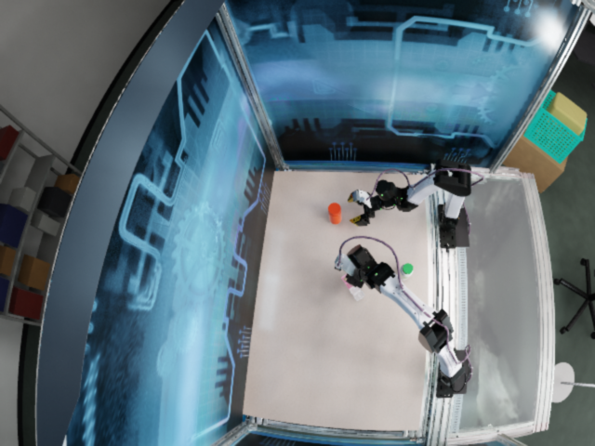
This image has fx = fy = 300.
### How far away from the viewer does the point at (423,359) sit? Tell me briefly.
The z-distance from the camera to the point at (423,359) is 1011 mm.

### Am I right that the point at (243,254) is closer to the camera than the point at (165,89), or not? Return a boolean.
False

### What's the distance to the point at (244,124) from the camera position? Tell me briefly.
The point at (244,124) has a depth from the camera of 1029 mm.

### In this image, is the point at (290,145) over 3000 mm away from the camera? Return a boolean.
False

